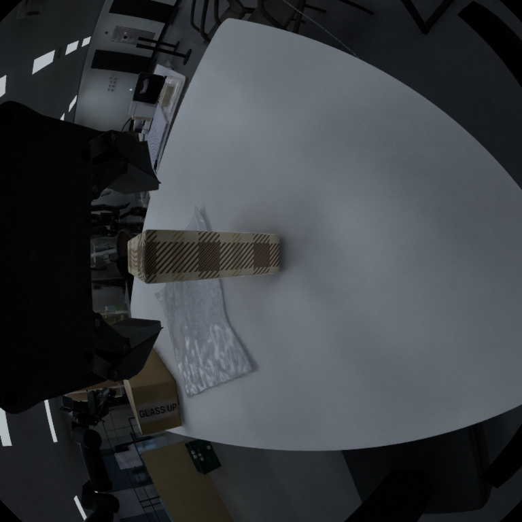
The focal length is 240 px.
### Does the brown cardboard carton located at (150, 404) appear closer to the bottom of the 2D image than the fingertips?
yep

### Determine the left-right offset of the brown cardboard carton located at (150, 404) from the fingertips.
18.1 centimetres to the left

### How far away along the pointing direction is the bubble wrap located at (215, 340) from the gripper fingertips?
12.5 centimetres

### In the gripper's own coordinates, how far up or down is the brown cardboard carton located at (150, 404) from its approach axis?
31.9 centimetres down

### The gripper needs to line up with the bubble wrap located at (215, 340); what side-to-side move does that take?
1.2 centimetres to the right

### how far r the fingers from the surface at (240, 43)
30.6 centimetres

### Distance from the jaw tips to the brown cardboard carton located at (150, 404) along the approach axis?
24.6 centimetres

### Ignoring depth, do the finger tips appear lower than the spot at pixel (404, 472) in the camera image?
nope

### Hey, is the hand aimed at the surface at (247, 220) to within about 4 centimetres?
nope

